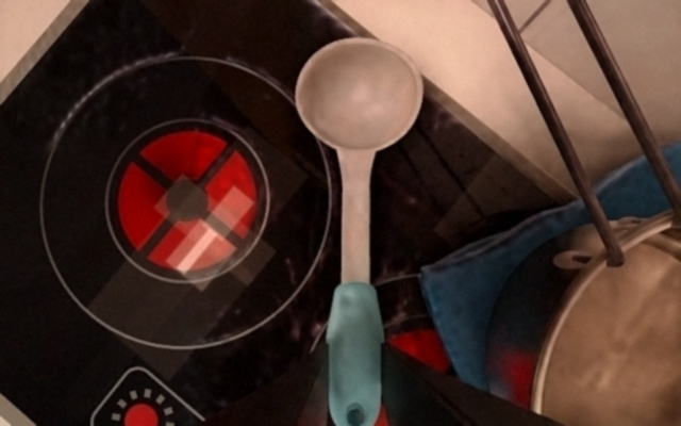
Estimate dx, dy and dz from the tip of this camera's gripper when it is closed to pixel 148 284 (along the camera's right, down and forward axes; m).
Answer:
(-0.074, -0.023, 0.004)

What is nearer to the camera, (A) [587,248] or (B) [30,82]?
(A) [587,248]

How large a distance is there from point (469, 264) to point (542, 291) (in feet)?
0.070

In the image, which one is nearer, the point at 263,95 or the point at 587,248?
the point at 587,248

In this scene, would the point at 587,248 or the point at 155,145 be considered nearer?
the point at 587,248

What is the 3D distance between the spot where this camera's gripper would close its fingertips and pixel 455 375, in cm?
3.8

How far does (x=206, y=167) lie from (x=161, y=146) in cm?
1.9

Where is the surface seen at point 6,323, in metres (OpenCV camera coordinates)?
(-0.122, 0.040, 0.093)

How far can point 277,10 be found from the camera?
9.6 centimetres

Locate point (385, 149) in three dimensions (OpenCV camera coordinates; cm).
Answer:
(1.7, -2.3, 9.4)

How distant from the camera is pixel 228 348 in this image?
93 millimetres

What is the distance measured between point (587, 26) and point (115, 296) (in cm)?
15.3

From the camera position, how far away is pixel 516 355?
0.222 feet

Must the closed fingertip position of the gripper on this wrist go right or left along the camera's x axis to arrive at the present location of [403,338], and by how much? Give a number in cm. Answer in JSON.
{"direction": "right", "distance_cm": 1.8}

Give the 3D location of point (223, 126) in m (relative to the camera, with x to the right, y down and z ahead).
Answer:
(-0.043, -0.032, 0.095)

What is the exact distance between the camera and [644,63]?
0.265 ft

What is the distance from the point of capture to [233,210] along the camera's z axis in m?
0.094

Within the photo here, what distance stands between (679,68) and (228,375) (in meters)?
0.175

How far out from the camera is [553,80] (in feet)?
0.325

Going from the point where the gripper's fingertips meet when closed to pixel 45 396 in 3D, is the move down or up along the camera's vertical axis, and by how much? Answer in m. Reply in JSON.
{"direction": "down", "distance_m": 0.018}

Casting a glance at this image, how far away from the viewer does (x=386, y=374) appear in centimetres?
7.5

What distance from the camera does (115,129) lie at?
3.75 inches

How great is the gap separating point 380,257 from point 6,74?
0.162 meters

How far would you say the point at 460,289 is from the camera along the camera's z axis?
0.285 ft

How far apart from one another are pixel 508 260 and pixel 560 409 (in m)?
0.051
